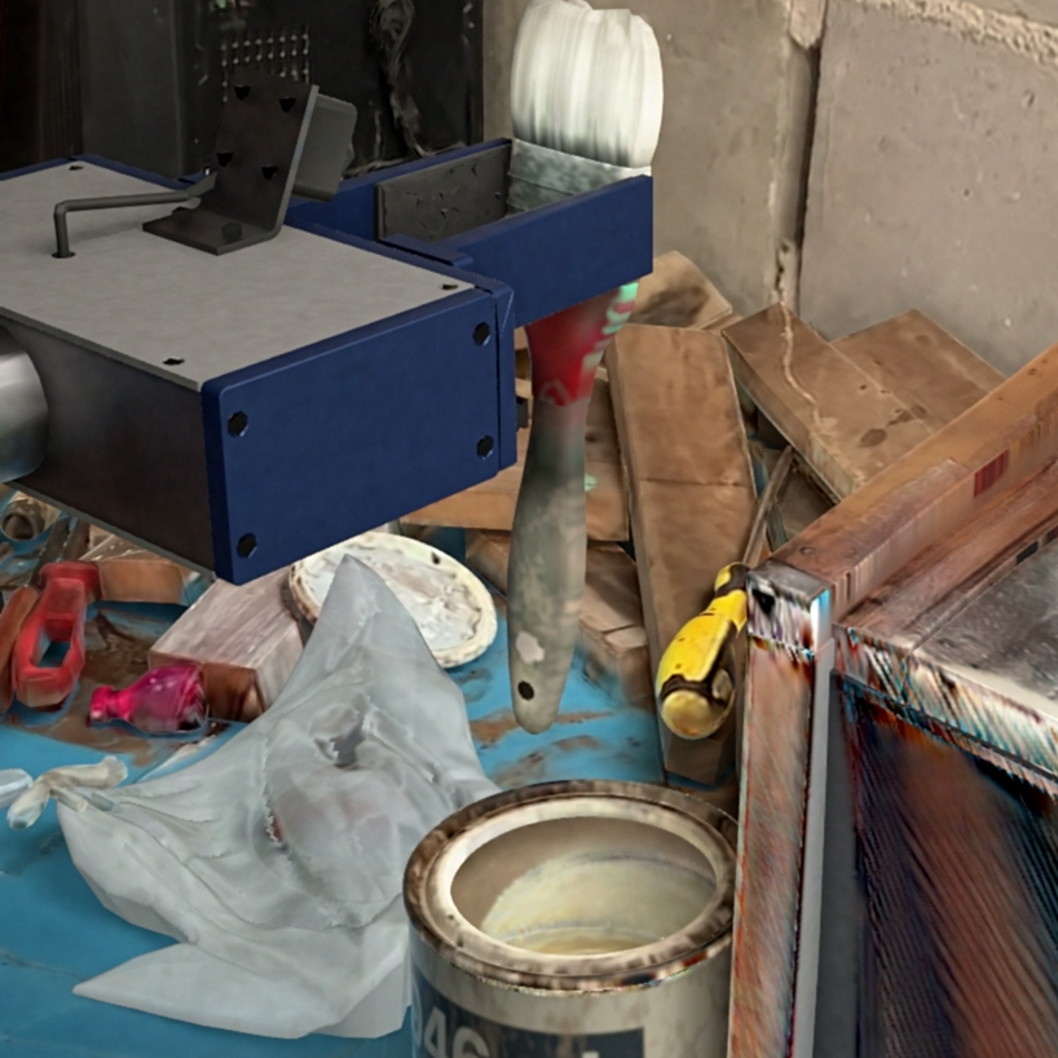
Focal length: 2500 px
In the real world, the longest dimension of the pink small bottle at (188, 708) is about 0.05 meters.
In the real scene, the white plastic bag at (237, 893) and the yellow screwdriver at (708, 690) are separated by 0.19 meters, point to point.
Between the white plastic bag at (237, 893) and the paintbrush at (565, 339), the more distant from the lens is the white plastic bag.
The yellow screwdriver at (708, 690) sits 0.97 meters from the camera.
